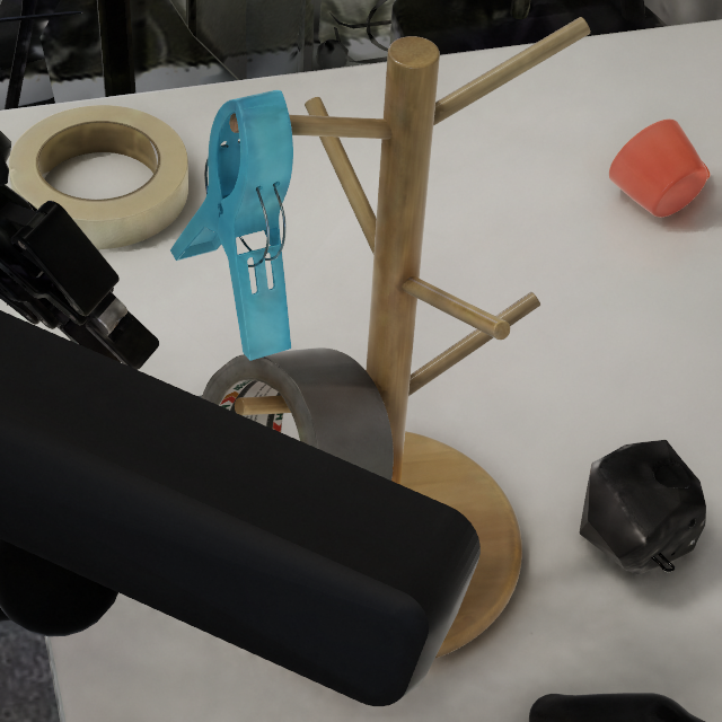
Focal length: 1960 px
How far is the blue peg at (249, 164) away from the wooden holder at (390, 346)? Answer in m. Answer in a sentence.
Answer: The blue peg at (249, 164) and the wooden holder at (390, 346) are 0.17m apart.
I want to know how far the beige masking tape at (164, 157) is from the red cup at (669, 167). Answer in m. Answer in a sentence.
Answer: The estimated distance from the red cup at (669, 167) to the beige masking tape at (164, 157) is 0.33m.
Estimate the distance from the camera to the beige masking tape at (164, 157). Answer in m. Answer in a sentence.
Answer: The beige masking tape at (164, 157) appears at a camera distance of 1.29m.
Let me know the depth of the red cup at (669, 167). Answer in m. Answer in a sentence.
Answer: The estimated depth of the red cup at (669, 167) from the camera is 1.27m.
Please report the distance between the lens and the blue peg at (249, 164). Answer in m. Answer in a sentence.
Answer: Looking through the camera, the blue peg at (249, 164) is about 0.83m away.
